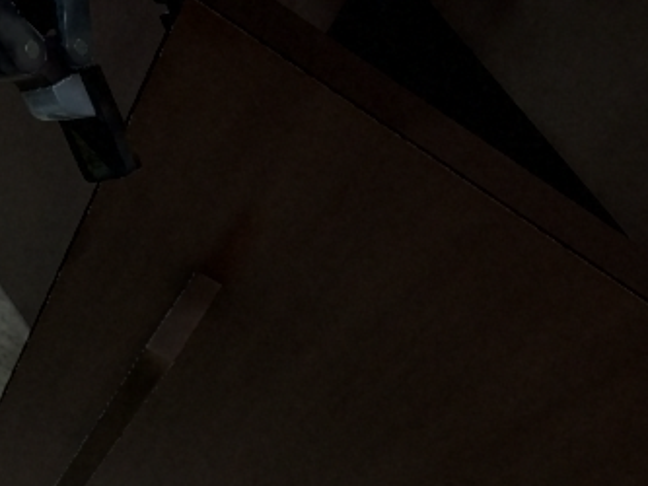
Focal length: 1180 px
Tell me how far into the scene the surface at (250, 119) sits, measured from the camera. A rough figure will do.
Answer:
40 cm.
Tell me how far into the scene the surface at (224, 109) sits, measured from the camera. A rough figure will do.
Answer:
40 cm.
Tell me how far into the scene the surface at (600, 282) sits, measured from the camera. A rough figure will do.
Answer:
39 cm.
